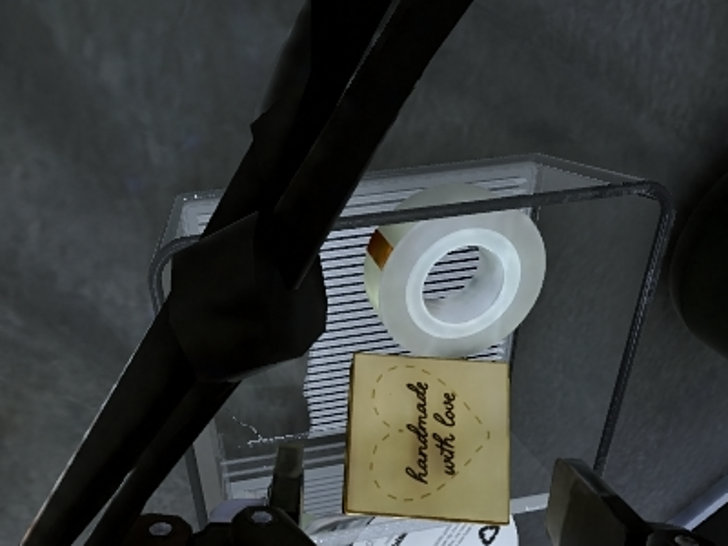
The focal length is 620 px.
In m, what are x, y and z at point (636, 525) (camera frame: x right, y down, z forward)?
(0.055, 0.052, 0.127)

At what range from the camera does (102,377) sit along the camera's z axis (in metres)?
0.194

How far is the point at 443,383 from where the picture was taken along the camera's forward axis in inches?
7.86

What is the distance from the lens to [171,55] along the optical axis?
16.9 cm

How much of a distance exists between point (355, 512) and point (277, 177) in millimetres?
168

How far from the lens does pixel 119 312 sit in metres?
0.192

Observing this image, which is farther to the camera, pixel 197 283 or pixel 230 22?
pixel 230 22

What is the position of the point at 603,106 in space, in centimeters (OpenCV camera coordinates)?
(7.1, -4.9, 21.0)

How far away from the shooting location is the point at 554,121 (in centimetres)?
20.4

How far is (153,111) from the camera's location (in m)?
0.173

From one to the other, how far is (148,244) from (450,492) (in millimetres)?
120

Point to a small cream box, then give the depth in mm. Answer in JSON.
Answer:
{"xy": [417, 450], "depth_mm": 191}

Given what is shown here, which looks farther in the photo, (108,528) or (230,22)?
(230,22)

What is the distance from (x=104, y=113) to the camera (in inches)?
6.67

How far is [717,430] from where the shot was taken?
0.291 meters

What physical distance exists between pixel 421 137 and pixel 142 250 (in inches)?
3.59

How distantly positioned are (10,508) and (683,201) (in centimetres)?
26.6

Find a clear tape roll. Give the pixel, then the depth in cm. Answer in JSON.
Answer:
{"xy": [441, 333], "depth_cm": 20.1}
